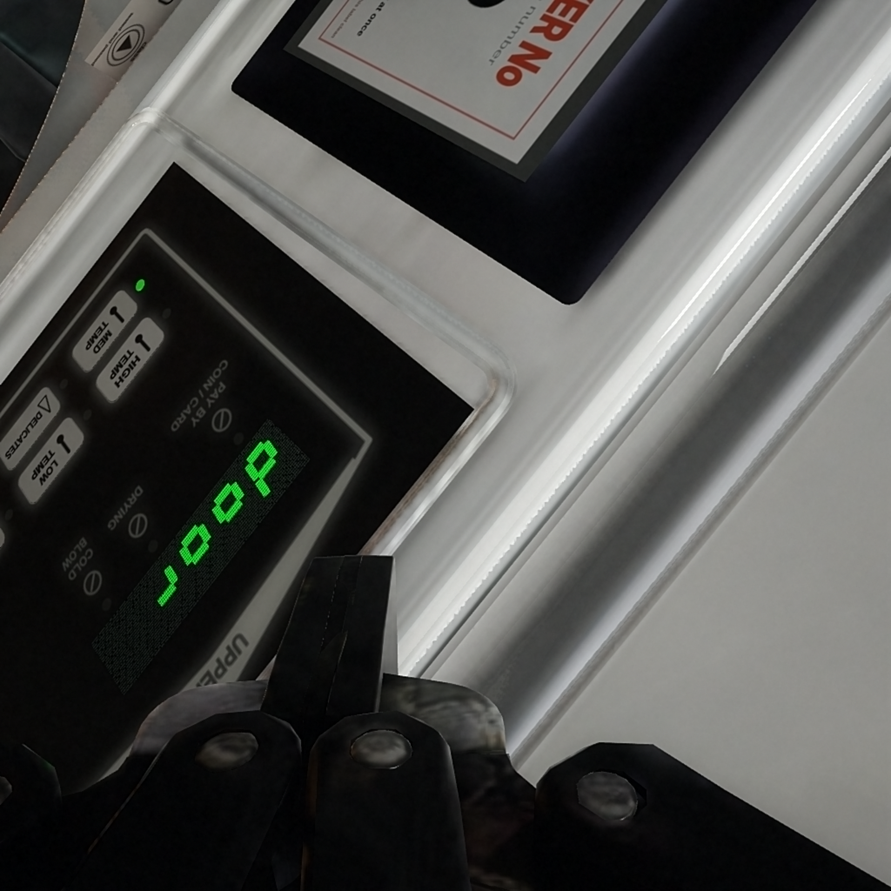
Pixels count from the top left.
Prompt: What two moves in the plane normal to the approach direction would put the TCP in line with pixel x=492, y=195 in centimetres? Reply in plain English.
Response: About 2.2 cm to the right and 5.0 cm up.

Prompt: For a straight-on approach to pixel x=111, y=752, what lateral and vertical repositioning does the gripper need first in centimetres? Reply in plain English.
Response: Correction is 6.1 cm to the left and 6.6 cm down.

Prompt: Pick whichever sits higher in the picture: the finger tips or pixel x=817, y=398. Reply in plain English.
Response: In the picture, pixel x=817, y=398 appears higher than the finger tips.

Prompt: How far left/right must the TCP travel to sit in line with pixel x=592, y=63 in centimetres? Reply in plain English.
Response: It comes to 4.4 cm to the right.

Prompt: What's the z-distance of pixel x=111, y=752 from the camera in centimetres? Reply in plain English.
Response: The depth is 20.2 cm.

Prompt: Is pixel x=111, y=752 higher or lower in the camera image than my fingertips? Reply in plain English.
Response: Pixel x=111, y=752 is lower in the camera image.

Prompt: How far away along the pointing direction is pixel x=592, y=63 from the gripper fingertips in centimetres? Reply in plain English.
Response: 10.9 cm from the fingertips.

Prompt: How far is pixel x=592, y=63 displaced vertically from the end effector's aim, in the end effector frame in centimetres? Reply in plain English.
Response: Move 7.8 cm up.

